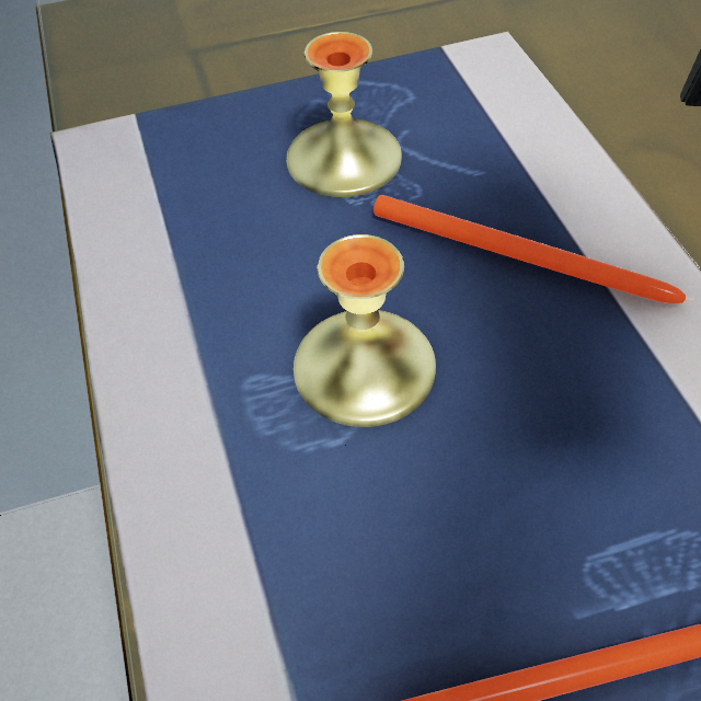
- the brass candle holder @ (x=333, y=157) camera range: 0.462 meters
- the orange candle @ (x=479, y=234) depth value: 0.425 meters
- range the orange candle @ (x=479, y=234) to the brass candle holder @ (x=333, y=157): 0.097 meters
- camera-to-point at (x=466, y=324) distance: 0.403 meters
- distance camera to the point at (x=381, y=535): 0.338 meters
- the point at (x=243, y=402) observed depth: 0.380 meters
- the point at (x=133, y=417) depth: 0.377 meters
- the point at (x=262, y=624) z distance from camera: 0.318 meters
